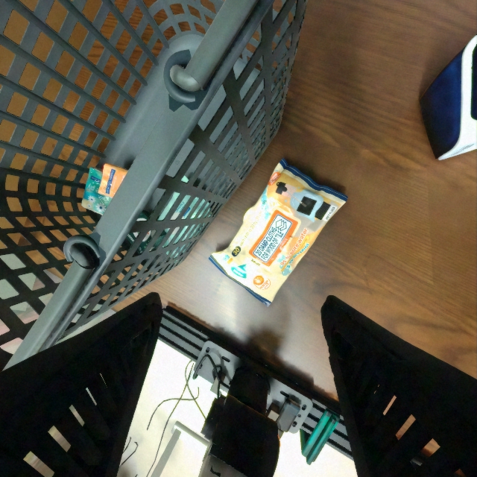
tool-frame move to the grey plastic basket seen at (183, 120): left by 1.0 inches, up by 3.0 inches, forward by 1.4 inches
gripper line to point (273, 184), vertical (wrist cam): up by 0.2 inches
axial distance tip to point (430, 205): 9.1 inches
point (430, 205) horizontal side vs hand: right
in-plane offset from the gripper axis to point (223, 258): left by 1.2 inches, down by 4.5 inches
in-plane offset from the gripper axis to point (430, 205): right by 11.0 inches, down by 0.9 inches
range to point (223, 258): 13.3 inches
